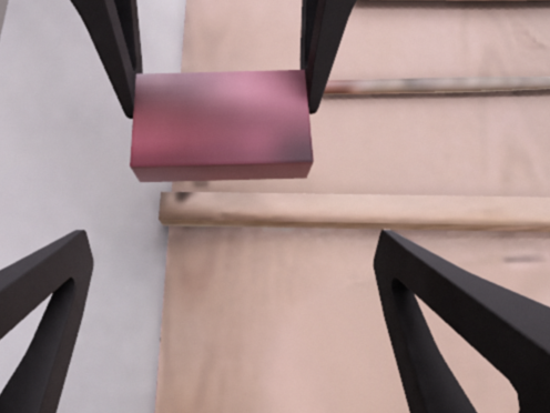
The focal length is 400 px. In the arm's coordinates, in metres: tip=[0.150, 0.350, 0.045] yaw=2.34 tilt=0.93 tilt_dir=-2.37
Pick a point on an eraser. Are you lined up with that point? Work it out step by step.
Eraser: pixel (274, 136)
Going straight down, the gripper lands at: (236, 293)
Gap right in the picture ~ 0.013 m
Gap up in the picture ~ 0.033 m
Picture right, in the arm's axes = (cos(yaw), sin(yaw)) = (cos(2.34), sin(2.34)) = (-0.696, 0.718)
Picture up, in the arm's axes = (-sin(yaw), cos(yaw)) = (-0.718, -0.696)
Move = gap right * picture right + gap up * picture up = 0.013 * (-0.696, 0.718) + 0.033 * (-0.718, -0.696) = (-0.033, -0.014) m
New position = tip + move = (0.150, 0.350) + (-0.033, -0.014) = (0.117, 0.336) m
Length of the move = sqrt((-0.033)**2 + (-0.014)**2) = 0.036 m
Lined up (within 0.02 m)? 0.036 >= 0.02, so no
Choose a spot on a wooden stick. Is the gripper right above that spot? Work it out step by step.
Wooden stick: pixel (474, 82)
Going straight down, the gripper lands at: (236, 293)
Gap right in the picture ~ 0.168 m
Gap up in the picture ~ 0.143 m
Picture right, in the arm's axes = (cos(yaw), sin(yaw)) = (cos(2.34), sin(2.34)) = (-0.696, 0.718)
Picture up, in the arm's axes = (-sin(yaw), cos(yaw)) = (-0.718, -0.696)
Move = gap right * picture right + gap up * picture up = 0.168 * (-0.696, 0.718) + 0.143 * (-0.718, -0.696) = (-0.220, 0.021) m
New position = tip + move = (0.150, 0.350) + (-0.220, 0.021) = (-0.070, 0.371) m
Length of the move = sqrt((-0.220)**2 + 0.021**2) = 0.221 m
Lined up (within 0.02 m)? 0.221 >= 0.02, so no
